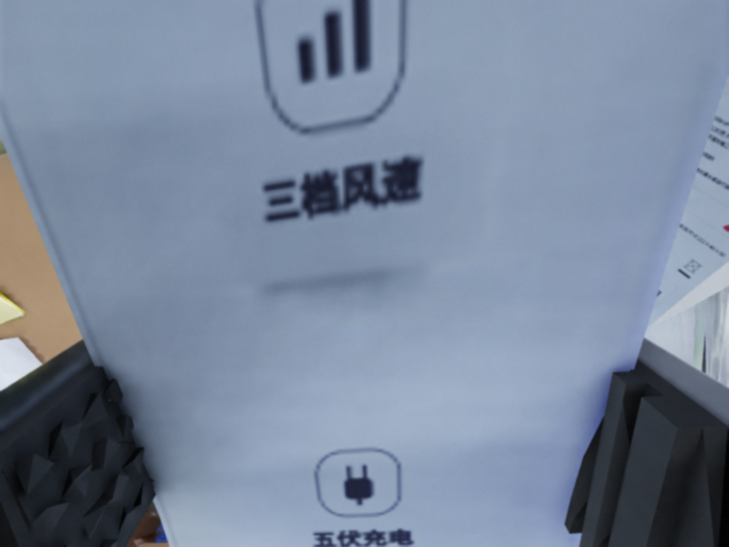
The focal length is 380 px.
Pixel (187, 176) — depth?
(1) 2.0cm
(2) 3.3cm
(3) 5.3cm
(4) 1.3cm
2
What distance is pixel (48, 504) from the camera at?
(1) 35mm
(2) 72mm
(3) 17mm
1
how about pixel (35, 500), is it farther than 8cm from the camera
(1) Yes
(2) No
2
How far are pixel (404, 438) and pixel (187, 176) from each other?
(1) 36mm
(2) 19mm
1
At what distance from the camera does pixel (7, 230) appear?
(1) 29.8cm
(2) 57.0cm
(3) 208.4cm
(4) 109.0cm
1
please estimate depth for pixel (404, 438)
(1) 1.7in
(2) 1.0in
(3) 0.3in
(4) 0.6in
1
